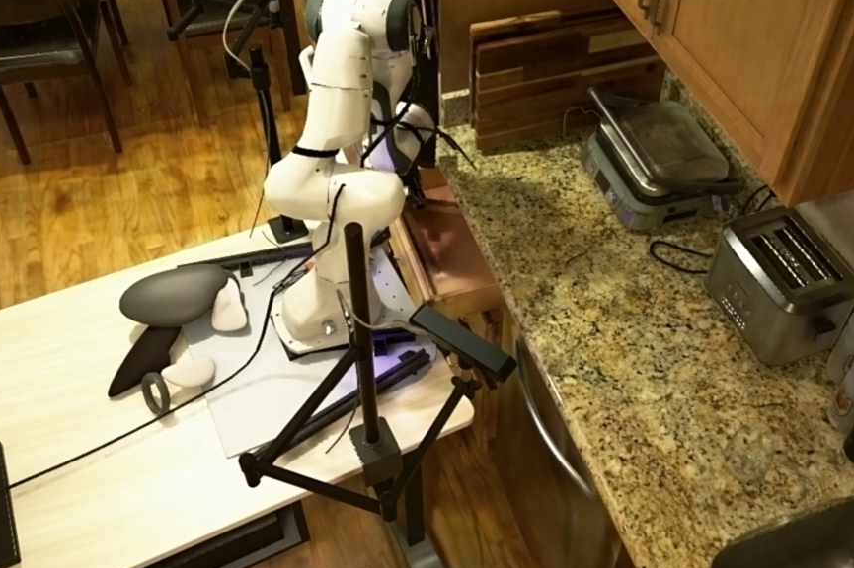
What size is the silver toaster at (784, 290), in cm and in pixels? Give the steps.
Physical size: about 33.1 cm
Edges: (724, 222), (832, 345)
Apparent size = sqrt((832 - 724)^2 + (345 - 222)^2) = 164 px
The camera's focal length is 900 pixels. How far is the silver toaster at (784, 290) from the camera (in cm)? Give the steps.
Distance from the camera = focal length * physical size / apparent size = 900 * 33.1 / 164 = 181.6 cm
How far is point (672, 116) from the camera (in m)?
2.143
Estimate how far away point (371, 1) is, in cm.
162.3
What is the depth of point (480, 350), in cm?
125.7
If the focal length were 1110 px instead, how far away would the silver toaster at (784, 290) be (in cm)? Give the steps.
Distance from the camera = focal length * physical size / apparent size = 1110 * 33.1 / 164 = 224.0 cm
